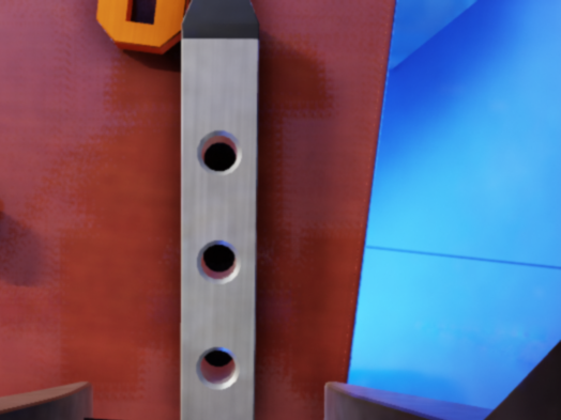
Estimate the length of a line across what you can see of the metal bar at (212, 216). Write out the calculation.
Real span: about 1.4 cm
Edges: (181, 216), (256, 216)
Span in pixels = 256 - 181 = 75 px
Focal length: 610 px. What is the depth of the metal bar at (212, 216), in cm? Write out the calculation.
Depth = focal length * real span / span in pixels = 610 * 1.4 / 75 = 11.4 cm
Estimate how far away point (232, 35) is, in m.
0.109
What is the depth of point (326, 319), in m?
0.128
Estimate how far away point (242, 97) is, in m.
0.110
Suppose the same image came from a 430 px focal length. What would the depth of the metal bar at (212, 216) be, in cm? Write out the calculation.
Depth = focal length * real span / span in pixels = 430 * 1.4 / 75 = 8.0 cm
